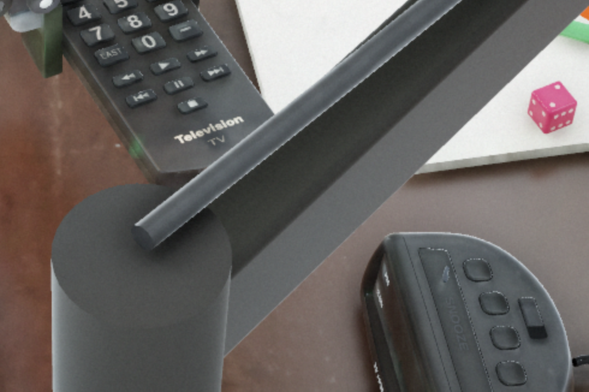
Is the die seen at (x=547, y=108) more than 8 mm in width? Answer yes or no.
Yes.
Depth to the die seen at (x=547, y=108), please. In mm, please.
924 mm.
